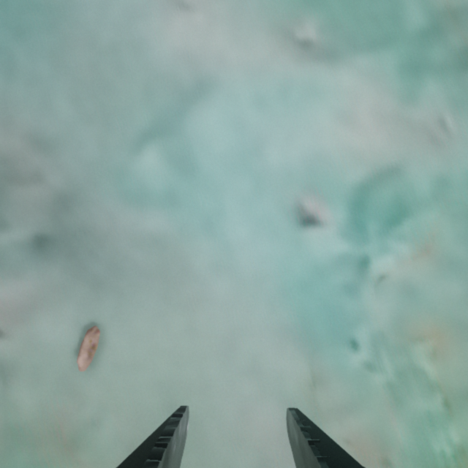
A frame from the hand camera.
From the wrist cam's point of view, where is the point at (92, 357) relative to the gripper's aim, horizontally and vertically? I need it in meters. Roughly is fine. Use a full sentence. In the plane at right angles to the fingers, the tool must move to align with the point at (92, 357) by 0.06 metres to the left and 0.00 metres up.
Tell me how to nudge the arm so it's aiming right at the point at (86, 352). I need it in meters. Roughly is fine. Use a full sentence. Getting the TCP in line with the point at (86, 352) takes 0.06 metres to the left and 0.01 metres up.
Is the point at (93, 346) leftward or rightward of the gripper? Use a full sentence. To bring the tool in line with the point at (93, 346), nudge it left.
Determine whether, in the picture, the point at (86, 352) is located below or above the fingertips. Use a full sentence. In the picture, the point at (86, 352) is above the fingertips.
